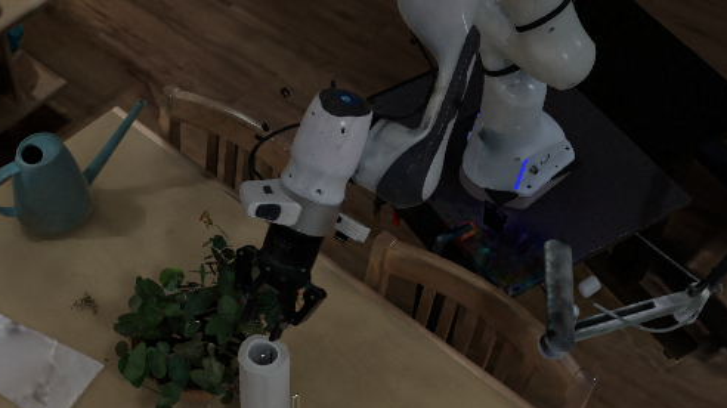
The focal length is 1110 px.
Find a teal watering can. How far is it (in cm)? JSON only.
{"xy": [37, 201], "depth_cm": 204.5}
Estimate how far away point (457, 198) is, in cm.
214.1
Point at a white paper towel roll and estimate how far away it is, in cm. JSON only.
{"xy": [272, 393], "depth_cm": 165.3}
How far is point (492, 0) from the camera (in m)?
1.863
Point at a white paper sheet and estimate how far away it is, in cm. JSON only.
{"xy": [12, 365], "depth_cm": 193.5}
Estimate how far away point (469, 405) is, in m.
1.920
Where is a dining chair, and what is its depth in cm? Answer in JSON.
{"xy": [390, 253], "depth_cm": 200.3}
